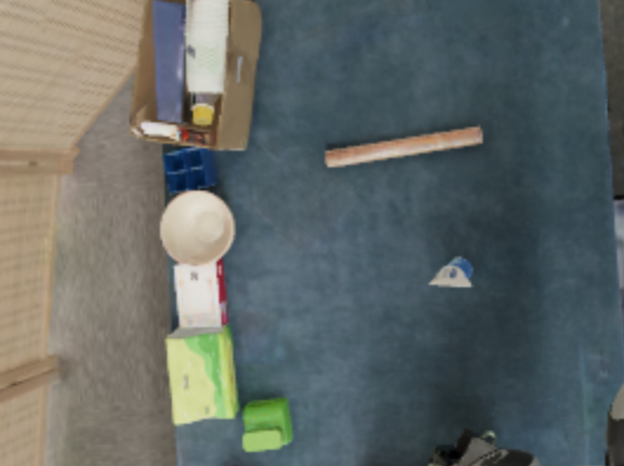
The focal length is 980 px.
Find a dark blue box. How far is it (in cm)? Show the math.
Position in the image: (175, 85)
Edge pixels: (170, 2), (175, 122)
Span in pixels = sqrt((175 - 170)**2 + (122 - 2)**2) = 120 px
True span ~ 17.7 cm
Depth = focal length * true span / span in pixels = 980 * 17.7 / 120 = 144.6 cm
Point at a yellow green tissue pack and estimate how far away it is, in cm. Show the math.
Position in the image: (213, 394)
Edge pixels: (197, 327), (206, 418)
Span in pixels = sqrt((206 - 197)**2 + (418 - 327)**2) = 91 px
True span ~ 13.6 cm
Depth = focal length * true span / span in pixels = 980 * 13.6 / 91 = 146.5 cm
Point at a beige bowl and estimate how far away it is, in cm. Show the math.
Position in the image: (208, 236)
Edge pixels: (160, 228), (234, 228)
Span in pixels = 234 - 160 = 74 px
True span ~ 11.6 cm
Depth = focal length * true span / span in pixels = 980 * 11.6 / 74 = 153.6 cm
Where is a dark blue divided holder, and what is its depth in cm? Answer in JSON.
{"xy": [180, 165], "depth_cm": 155.5}
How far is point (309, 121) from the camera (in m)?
1.549
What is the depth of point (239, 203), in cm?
156.0
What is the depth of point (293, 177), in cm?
154.9
